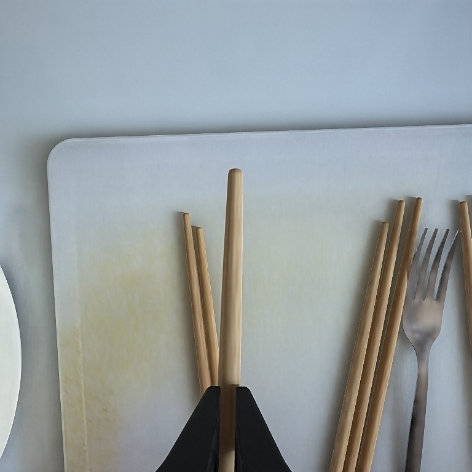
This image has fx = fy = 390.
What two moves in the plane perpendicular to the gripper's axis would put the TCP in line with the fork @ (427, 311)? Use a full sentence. It's 11.0 centimetres to the right and 4.2 centimetres down in the gripper's frame.
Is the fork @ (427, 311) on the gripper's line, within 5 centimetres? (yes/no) no
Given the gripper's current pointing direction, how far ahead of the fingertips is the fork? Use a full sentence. In the gripper's forward direction, the gap from the tips to the fork measures 10.8 centimetres.
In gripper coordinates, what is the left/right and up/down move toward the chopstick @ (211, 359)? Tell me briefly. You'd move 1.2 centimetres to the left and 6.4 centimetres down.
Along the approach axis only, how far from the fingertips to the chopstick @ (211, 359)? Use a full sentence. The gripper's remaining advance to be level with the chopstick @ (211, 359) is 9.5 centimetres.
